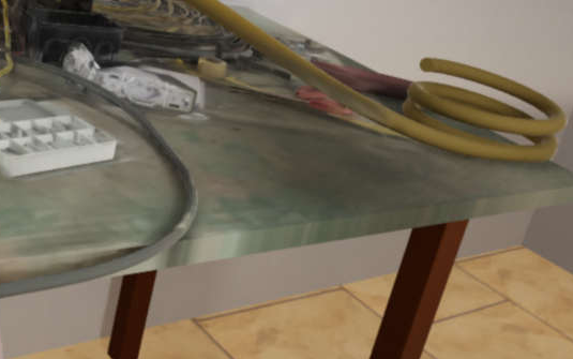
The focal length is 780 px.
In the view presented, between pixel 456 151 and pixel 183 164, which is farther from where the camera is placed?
pixel 456 151

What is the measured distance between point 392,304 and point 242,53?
0.379 metres

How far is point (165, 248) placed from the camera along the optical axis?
1.635 ft

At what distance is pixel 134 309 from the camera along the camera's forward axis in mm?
1500

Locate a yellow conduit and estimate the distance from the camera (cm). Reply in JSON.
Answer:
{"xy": [452, 138], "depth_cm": 84.8}

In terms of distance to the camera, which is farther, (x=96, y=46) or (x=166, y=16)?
(x=166, y=16)

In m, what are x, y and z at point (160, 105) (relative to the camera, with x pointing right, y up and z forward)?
(-0.120, 0.070, 0.736)

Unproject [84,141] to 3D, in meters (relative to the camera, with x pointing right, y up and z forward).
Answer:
(-0.159, 0.029, 0.606)

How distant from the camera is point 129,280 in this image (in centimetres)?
148.9

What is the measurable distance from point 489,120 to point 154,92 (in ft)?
1.228

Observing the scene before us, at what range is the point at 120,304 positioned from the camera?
151.8 cm

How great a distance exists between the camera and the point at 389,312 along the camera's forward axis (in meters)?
1.021

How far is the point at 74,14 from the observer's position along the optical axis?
2.784 feet

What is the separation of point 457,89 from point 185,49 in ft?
1.174

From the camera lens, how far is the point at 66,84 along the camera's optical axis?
2.478 ft

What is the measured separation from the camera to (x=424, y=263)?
38.35 inches

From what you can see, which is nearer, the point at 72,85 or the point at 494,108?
the point at 72,85

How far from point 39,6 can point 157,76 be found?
0.234m
